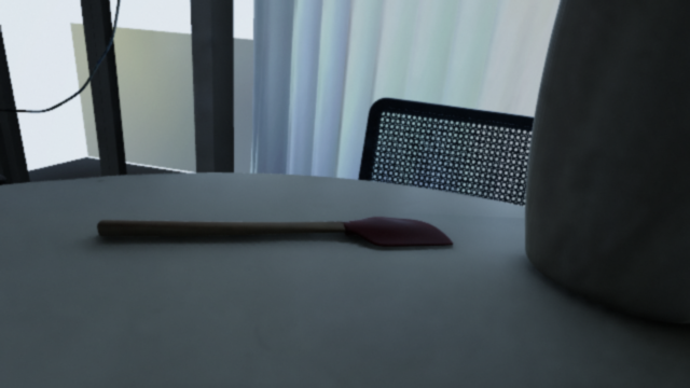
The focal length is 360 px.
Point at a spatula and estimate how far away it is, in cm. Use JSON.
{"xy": [410, 234], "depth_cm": 36.7}
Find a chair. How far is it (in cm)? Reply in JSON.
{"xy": [464, 113], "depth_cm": 90.2}
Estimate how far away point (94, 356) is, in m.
0.196
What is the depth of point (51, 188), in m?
0.414
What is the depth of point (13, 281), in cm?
25.0
